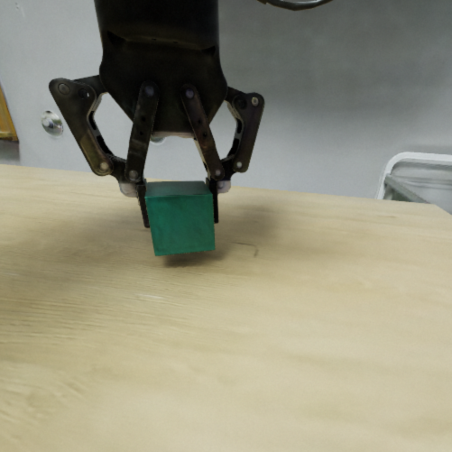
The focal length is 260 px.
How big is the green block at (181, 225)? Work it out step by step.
Actual size: about 6.5 cm
Opposite edges: (177, 181), (184, 253)
Apparent size = sqrt((184 - 177)^2 + (253 - 181)^2) = 72 px
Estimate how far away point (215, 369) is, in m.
0.138
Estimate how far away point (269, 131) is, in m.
0.796
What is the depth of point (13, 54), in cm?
79.1
